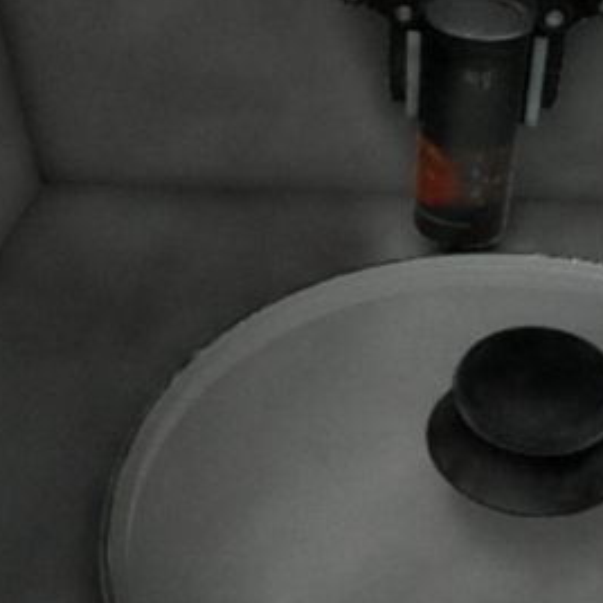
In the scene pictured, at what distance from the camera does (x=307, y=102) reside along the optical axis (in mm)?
423

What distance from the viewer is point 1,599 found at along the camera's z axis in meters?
0.277

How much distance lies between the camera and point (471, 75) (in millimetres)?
354

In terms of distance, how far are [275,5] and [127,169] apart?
0.342ft

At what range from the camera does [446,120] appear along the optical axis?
36.8 cm

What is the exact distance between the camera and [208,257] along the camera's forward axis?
0.411 meters

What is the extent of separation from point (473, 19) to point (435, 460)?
0.573ft

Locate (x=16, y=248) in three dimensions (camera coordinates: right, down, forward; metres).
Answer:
(-0.116, -0.021, 0.422)

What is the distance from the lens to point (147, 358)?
14.16 inches

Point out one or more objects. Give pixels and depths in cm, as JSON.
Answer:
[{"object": "small black container", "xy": [453, 109], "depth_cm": 36.4}]

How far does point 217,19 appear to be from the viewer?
407 millimetres

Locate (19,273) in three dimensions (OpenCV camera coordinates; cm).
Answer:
(-11.1, -1.0, 40.7)

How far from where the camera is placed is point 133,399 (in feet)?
1.123
